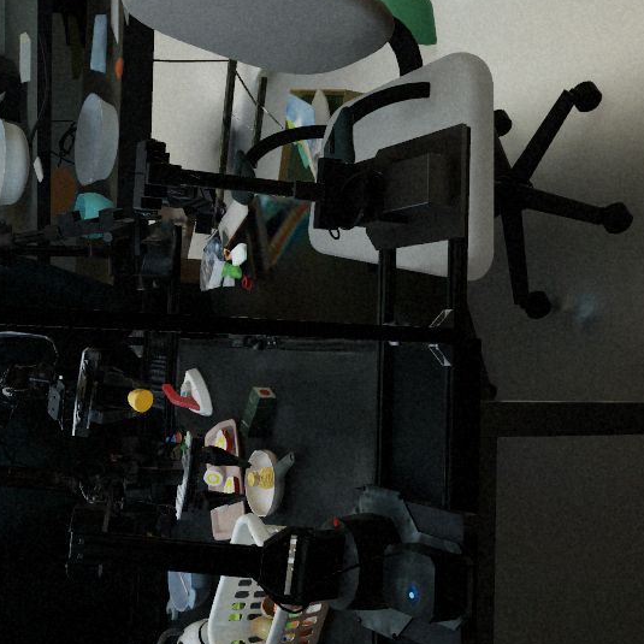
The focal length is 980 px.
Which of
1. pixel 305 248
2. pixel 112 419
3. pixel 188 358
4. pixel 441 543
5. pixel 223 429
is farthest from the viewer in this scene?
pixel 305 248

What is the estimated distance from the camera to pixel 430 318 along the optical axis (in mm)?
2398

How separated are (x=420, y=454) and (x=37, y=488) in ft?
3.259

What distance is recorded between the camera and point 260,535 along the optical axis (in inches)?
61.71

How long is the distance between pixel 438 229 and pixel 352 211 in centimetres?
13.1

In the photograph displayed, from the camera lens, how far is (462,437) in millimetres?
1310

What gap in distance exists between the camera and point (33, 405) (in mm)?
2236

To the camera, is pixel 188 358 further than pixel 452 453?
Yes

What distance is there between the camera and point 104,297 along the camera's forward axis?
236.5 centimetres

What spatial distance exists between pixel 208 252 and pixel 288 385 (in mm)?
795

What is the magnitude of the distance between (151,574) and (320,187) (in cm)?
125.6

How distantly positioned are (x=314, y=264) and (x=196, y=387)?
1.474ft

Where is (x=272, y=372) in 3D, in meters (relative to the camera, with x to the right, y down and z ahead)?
(-0.090, 0.092, 1.795)

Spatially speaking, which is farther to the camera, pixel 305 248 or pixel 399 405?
pixel 305 248

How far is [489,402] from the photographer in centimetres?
136.6

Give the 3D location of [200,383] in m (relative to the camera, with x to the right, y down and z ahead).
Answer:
(-0.252, 0.127, 2.043)

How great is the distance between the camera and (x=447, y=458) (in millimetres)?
1314

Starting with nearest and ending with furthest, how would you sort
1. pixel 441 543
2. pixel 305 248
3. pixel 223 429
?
1. pixel 441 543
2. pixel 223 429
3. pixel 305 248

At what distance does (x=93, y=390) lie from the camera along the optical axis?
1693 mm

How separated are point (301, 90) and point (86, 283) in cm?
77.3

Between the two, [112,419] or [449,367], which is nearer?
[449,367]

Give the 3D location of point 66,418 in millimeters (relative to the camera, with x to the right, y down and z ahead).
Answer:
(-416, 157, 1608)

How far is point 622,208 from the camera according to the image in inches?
80.07
